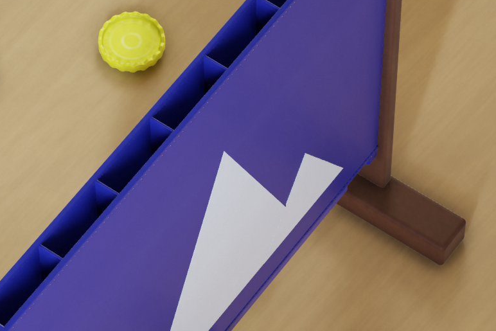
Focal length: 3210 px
width of the yellow disc at pixel (134, 42) (meters)? Tell me briefly. -> That'd be about 0.03m.
Work out how far the yellow disc at pixel (134, 42) is from the camera's viewpoint. (in meters) Tell me briefly. -> Looks like 1.53m.
